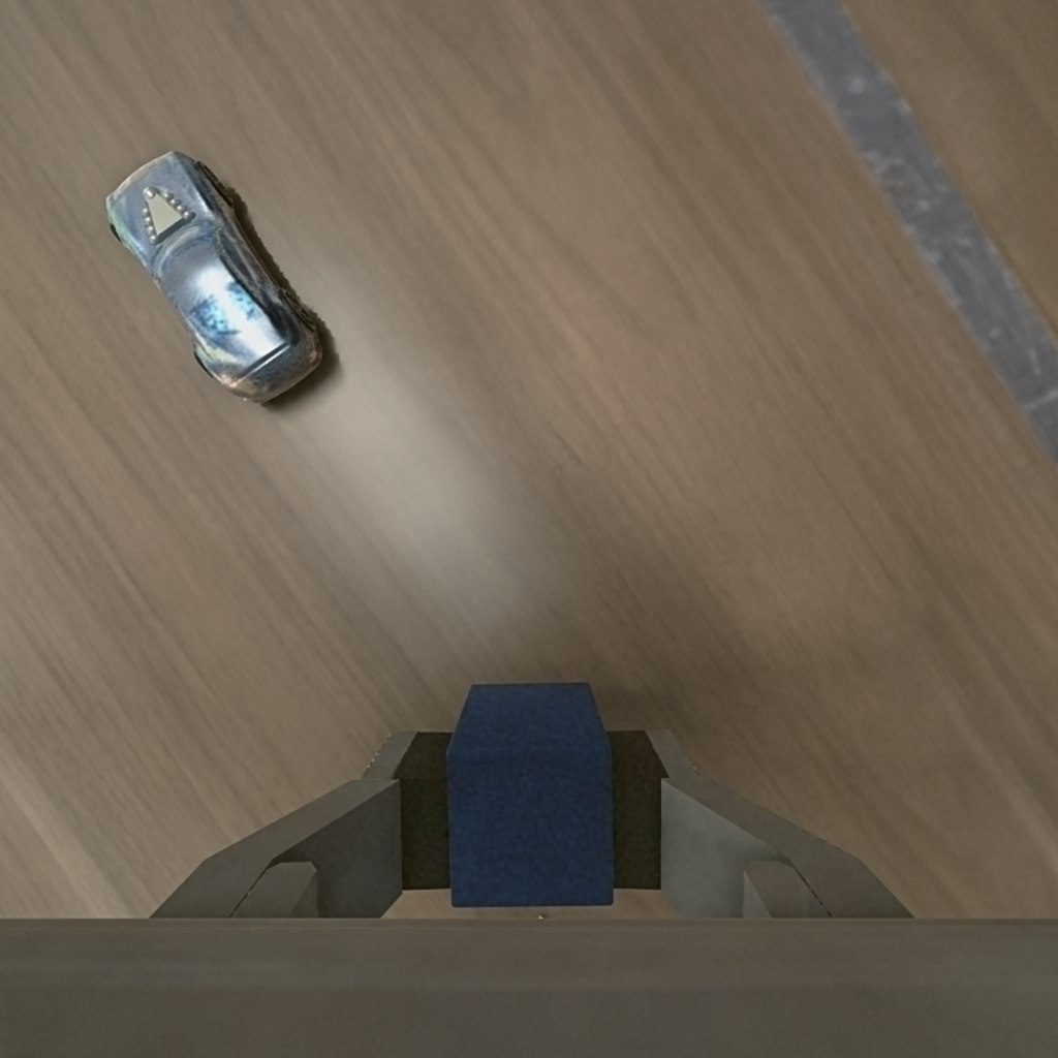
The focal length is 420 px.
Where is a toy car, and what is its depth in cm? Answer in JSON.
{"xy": [227, 304], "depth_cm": 11.7}
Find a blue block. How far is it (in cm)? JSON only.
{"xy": [558, 841], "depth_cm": 6.3}
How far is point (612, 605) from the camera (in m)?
0.139
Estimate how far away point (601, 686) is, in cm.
14.0
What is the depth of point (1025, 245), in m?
0.132
